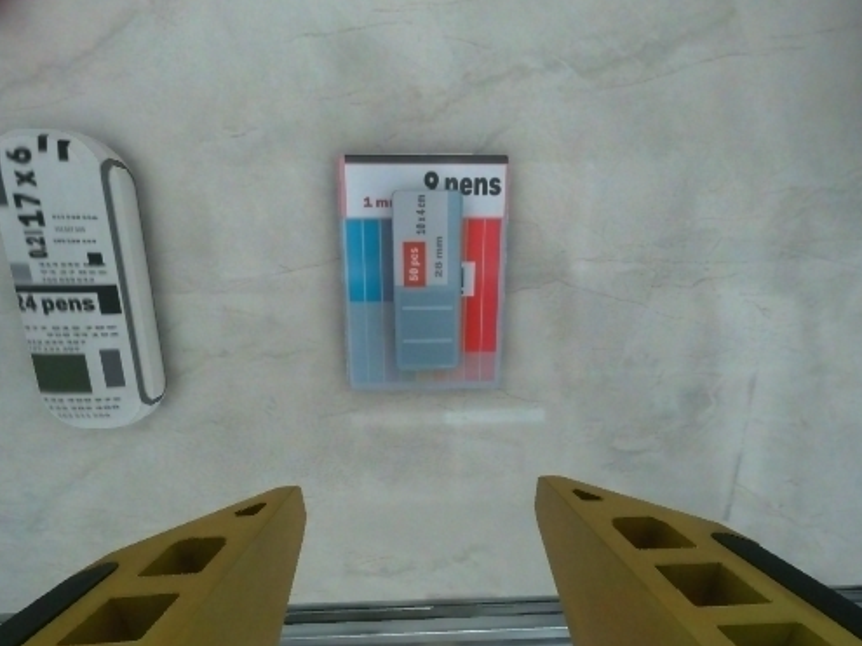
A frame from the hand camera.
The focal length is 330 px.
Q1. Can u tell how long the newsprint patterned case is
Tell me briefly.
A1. around 15.9 cm

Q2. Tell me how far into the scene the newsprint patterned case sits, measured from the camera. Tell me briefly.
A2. Approximately 16.8 cm.

